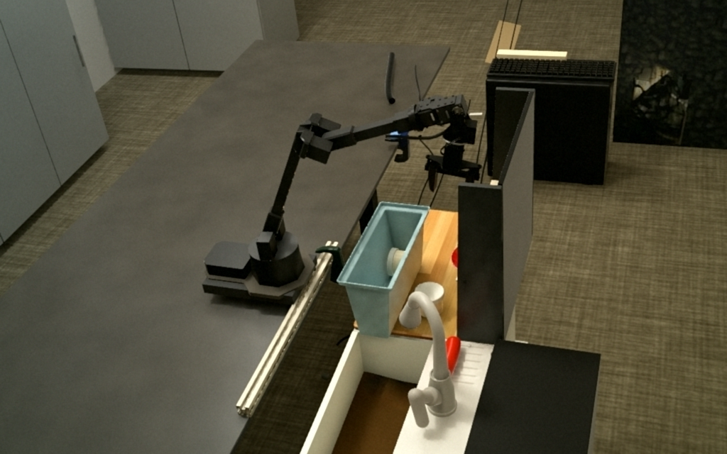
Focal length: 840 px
From where this photo was taken, how far away is the light blue bin located at (385,230)?
A. 6 ft B. 3 ft
=> A. 6 ft
From where this photo was taken, how far away is the black ridged slab located at (510,67)?
A. 10 ft B. 66 ft C. 19 ft D. 35 ft
=> A. 10 ft
From where this photo was taken, how far away is the spot at pixel (394,79)?
A. 1 ft B. 4 ft C. 8 ft D. 2 ft
=> C. 8 ft
From where this photo was taken, how far away is the spot at pixel (253,352)?
A. 10 ft B. 5 ft
=> B. 5 ft
From where this photo was taken, how far away is the spot at pixel (113,371)?
A. 39 ft B. 20 ft C. 10 ft D. 5 ft
=> D. 5 ft
